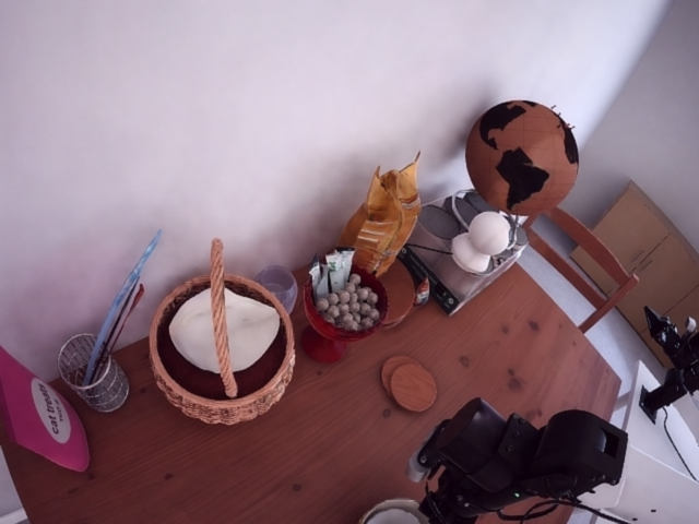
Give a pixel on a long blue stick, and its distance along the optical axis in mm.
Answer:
(141,262), 319 mm

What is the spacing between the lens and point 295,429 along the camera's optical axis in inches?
18.63

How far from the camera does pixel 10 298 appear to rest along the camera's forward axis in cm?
25.7

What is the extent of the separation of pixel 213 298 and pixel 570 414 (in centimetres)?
32.0

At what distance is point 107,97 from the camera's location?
0.219 metres

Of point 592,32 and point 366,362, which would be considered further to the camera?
point 592,32

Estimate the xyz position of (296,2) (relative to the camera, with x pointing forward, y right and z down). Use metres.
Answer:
(0.266, -0.050, -0.243)

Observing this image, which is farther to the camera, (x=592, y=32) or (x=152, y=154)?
(x=592, y=32)

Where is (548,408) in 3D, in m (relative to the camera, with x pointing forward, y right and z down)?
(0.624, 0.424, 0.312)

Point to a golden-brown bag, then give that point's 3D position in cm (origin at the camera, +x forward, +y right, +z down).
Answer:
(397, 218), at (52.1, 7.1, -6.4)

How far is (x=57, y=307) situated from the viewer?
1.047ft

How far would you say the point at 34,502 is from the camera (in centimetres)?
25.8

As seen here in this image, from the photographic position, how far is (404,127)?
55.3cm

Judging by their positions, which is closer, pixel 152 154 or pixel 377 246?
pixel 152 154

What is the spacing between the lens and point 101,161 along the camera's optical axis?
25.5 cm

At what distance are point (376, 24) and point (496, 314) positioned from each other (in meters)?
0.648

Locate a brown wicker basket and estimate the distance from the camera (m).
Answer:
(257, 403), 0.394 m

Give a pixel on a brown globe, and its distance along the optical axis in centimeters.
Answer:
(522, 150), 55.8 centimeters

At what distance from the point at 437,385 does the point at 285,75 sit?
1.775 feet

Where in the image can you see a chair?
(577, 281)

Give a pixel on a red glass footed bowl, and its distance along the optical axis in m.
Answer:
(334, 344), 0.565 m

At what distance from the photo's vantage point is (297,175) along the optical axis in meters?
0.471

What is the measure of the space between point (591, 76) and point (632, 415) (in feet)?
4.243
